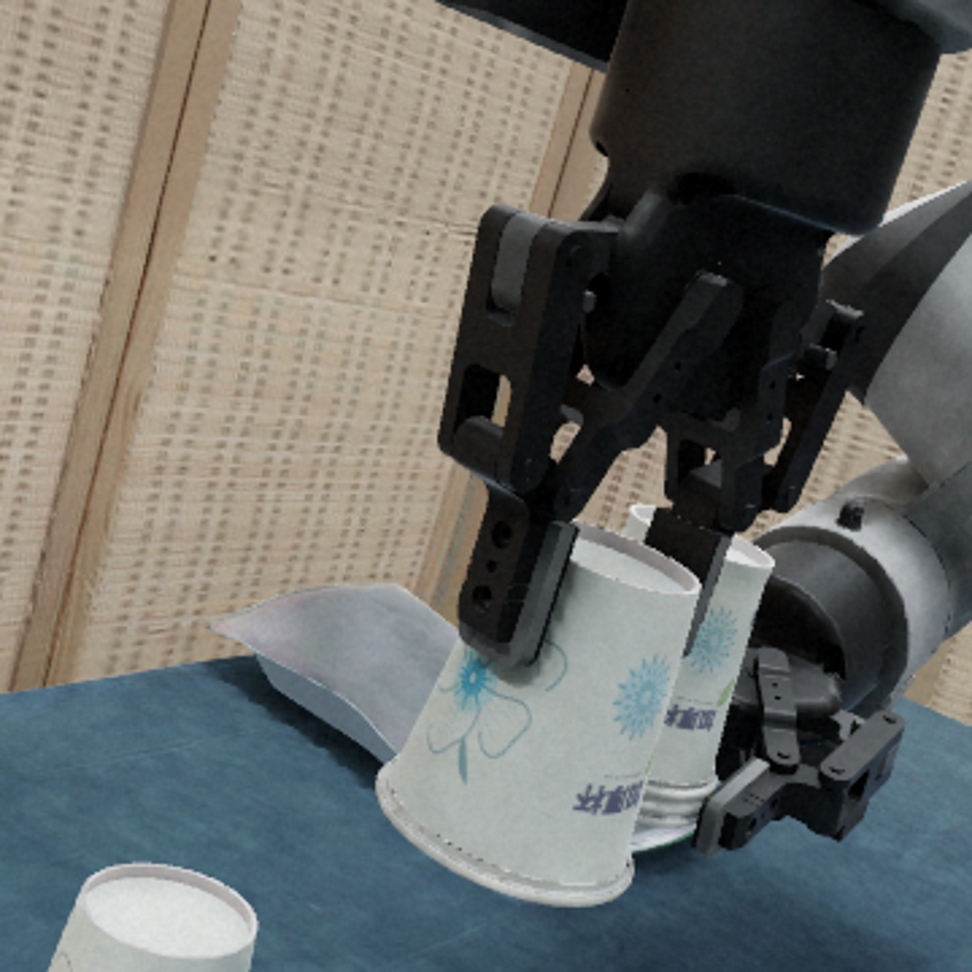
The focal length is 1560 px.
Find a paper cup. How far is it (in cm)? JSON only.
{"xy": [527, 773], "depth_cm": 38.0}
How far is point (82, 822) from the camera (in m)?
0.666
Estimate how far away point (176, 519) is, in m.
1.315
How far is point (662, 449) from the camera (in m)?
1.615
